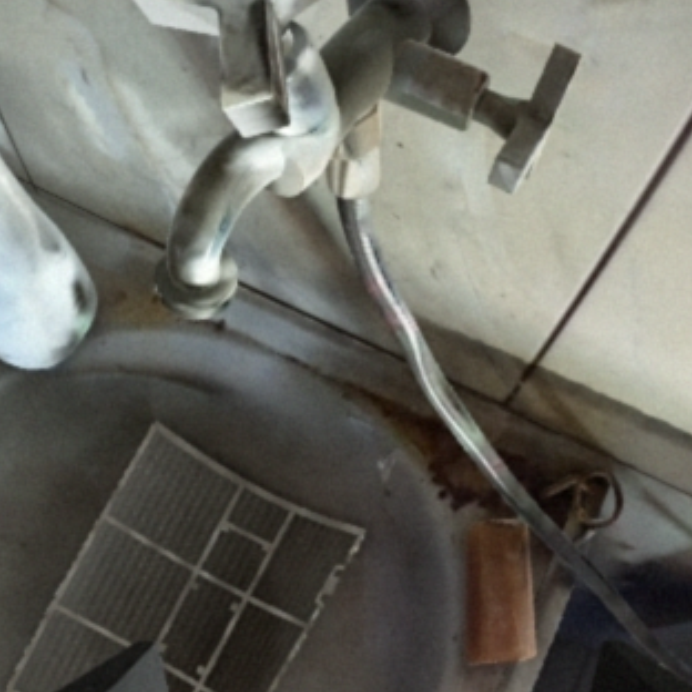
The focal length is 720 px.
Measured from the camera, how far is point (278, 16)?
15.2 cm

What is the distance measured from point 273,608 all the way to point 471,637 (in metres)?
0.208

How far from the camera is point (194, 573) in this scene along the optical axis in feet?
2.103

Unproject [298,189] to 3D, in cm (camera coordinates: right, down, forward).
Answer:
(-1.4, -4.6, 20.9)

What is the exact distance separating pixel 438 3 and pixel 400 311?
0.544 feet

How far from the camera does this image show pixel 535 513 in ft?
1.502

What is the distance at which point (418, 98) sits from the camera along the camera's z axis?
0.227 metres

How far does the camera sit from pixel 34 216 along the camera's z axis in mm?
466

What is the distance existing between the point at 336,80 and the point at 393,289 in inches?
5.99

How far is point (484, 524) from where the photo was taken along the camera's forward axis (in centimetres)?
48.8

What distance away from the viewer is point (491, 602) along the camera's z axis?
0.459 meters

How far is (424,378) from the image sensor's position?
1.263ft

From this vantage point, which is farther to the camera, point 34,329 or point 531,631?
point 34,329

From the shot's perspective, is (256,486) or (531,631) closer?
(531,631)

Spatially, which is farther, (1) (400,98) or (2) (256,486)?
(2) (256,486)

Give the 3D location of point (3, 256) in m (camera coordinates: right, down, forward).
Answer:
(-0.236, -0.061, 0.455)

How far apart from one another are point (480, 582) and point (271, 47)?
0.417 meters
